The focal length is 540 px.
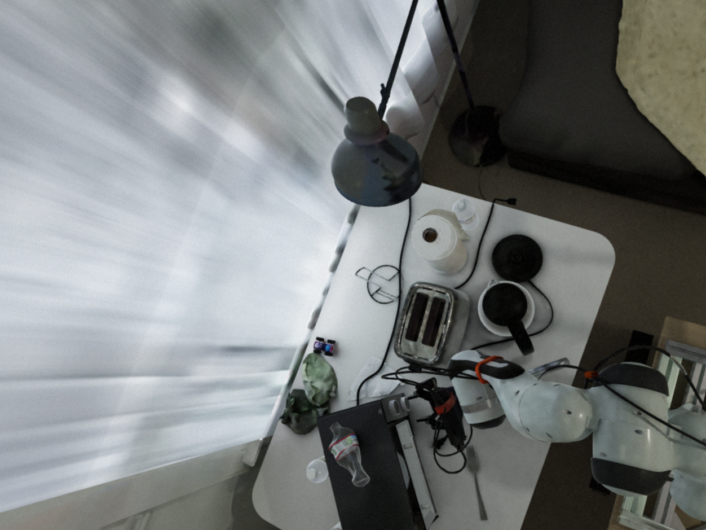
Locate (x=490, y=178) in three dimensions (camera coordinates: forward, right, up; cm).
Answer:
(244.4, 62.2, 39.3)

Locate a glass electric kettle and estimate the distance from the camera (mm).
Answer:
[511,315], 1412 mm

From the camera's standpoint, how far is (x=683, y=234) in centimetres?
216.2

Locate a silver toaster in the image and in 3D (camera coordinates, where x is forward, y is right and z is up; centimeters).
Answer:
(440, 317), at (160.4, 25.9, -15.6)

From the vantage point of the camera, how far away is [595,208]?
2.28 meters

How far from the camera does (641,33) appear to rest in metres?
1.87

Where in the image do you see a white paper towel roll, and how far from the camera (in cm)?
(441, 239), 142.1 cm

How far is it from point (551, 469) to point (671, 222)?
1.11 metres

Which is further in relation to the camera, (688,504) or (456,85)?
(456,85)

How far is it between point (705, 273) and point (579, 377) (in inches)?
24.87

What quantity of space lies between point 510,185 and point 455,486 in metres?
1.36

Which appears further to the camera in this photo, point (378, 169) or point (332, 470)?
point (332, 470)

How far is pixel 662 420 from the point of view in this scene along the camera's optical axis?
0.85 m

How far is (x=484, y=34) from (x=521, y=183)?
2.505 feet

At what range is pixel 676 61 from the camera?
5.971 ft

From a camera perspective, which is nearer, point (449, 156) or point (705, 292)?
point (705, 292)

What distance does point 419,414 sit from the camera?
5.368 feet

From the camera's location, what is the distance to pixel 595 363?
218.2 centimetres

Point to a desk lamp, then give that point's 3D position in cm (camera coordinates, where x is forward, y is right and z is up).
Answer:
[357,175], at (116.7, 1.0, 19.2)

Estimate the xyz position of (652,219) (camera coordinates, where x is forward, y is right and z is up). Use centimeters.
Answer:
(220.6, 122.6, 18.7)

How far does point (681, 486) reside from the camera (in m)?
1.05
